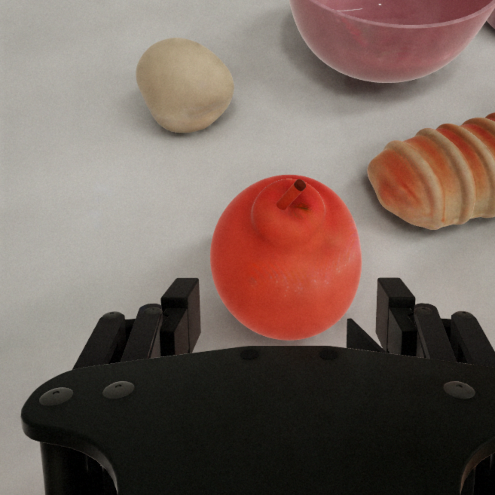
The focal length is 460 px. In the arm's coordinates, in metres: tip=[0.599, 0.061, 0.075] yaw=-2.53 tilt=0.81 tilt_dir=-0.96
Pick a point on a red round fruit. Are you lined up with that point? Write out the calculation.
Red round fruit: pixel (255, 258)
Where the gripper would land, going straight down: (286, 386)
Gap right in the picture ~ -0.013 m
Gap up in the picture ~ 0.031 m
Picture right, in the arm's axes = (cos(yaw), sin(yaw)) = (cos(-2.53), sin(-2.53)) = (-0.819, -0.574)
Picture up, in the arm's axes = (-sin(yaw), cos(yaw)) = (0.574, -0.819)
Move = gap right * picture right + gap up * picture up = -0.013 * (-0.819, -0.574) + 0.031 * (0.574, -0.819) = (0.028, -0.018) m
Goal = tip + move = (0.599, 0.061) + (0.028, -0.018) = (0.627, 0.043) m
Distance to move = sqrt(0.028**2 + (-0.018)**2) = 0.033 m
Lined up (within 0.02 m)? 0.033 >= 0.02, so no
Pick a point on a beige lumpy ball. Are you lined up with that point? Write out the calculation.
Beige lumpy ball: pixel (183, 80)
Where the gripper would land, going straight down: (286, 386)
Gap right in the picture ~ -0.064 m
Gap up in the picture ~ 0.170 m
Picture right, in the arm's axes = (cos(yaw), sin(yaw)) = (cos(-2.53), sin(-2.53)) = (-0.819, -0.574)
Picture up, in the arm's axes = (-sin(yaw), cos(yaw)) = (0.574, -0.819)
Move = gap right * picture right + gap up * picture up = -0.064 * (-0.819, -0.574) + 0.170 * (0.574, -0.819) = (0.150, -0.102) m
Goal = tip + move = (0.599, 0.061) + (0.150, -0.102) = (0.749, -0.041) m
Distance to move = sqrt(0.150**2 + (-0.102)**2) = 0.181 m
Lined up (within 0.02 m)? 0.181 >= 0.02, so no
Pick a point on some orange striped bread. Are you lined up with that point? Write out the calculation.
Orange striped bread: pixel (413, 187)
Where the gripper would land, going straight down: (286, 386)
Gap right in the picture ~ 0.068 m
Gap up in the picture ~ 0.094 m
Picture right, in the arm's axes = (cos(yaw), sin(yaw)) = (cos(-2.53), sin(-2.53)) = (-0.819, -0.574)
Picture up, in the arm's axes = (-sin(yaw), cos(yaw)) = (0.574, -0.819)
Move = gap right * picture right + gap up * picture up = 0.068 * (-0.819, -0.574) + 0.094 * (0.574, -0.819) = (-0.002, -0.116) m
Goal = tip + move = (0.599, 0.061) + (-0.002, -0.116) = (0.597, -0.055) m
Distance to move = sqrt((-0.002)**2 + (-0.116)**2) = 0.116 m
Lined up (within 0.02 m)? 0.116 >= 0.02, so no
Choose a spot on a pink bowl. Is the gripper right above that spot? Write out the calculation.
Pink bowl: pixel (420, 11)
Where the gripper would land, going straight down: (286, 386)
Gap right in the picture ~ 0.108 m
Gap up in the picture ~ 0.290 m
Picture right, in the arm's axes = (cos(yaw), sin(yaw)) = (cos(-2.53), sin(-2.53)) = (-0.819, -0.574)
Picture up, in the arm's axes = (-sin(yaw), cos(yaw)) = (0.574, -0.819)
Move = gap right * picture right + gap up * picture up = 0.108 * (-0.819, -0.574) + 0.290 * (0.574, -0.819) = (0.078, -0.300) m
Goal = tip + move = (0.599, 0.061) + (0.078, -0.300) = (0.677, -0.239) m
Distance to move = sqrt(0.078**2 + (-0.300)**2) = 0.310 m
Lined up (within 0.02 m)? 0.310 >= 0.02, so no
